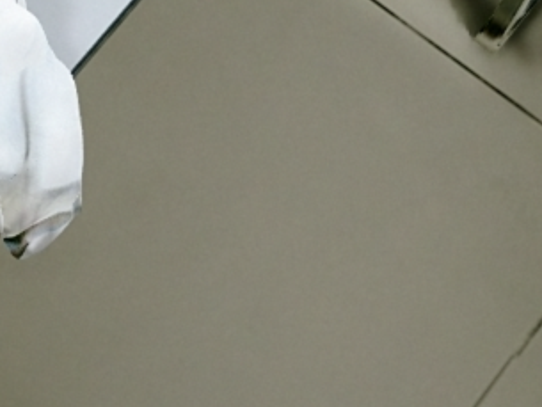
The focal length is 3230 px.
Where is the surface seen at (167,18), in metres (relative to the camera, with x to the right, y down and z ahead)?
(-0.094, -0.169, 2.953)

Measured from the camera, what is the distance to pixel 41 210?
1.89 meters

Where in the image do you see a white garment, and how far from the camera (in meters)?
[34,93], 1.875 meters

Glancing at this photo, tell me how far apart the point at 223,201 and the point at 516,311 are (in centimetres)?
28.1

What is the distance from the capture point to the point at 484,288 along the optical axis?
2.90 m

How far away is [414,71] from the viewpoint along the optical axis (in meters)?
2.99

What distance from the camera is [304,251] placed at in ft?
9.45

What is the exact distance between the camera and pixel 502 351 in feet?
9.45

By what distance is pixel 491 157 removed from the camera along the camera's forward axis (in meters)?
2.97

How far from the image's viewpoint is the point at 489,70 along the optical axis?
301.2 centimetres

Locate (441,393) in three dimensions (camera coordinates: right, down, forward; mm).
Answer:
(150, 167, 2848)

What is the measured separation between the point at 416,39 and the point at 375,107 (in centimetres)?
8.7

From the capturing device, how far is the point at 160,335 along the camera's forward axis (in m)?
2.81

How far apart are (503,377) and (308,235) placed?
0.704ft

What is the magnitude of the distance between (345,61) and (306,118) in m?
0.07
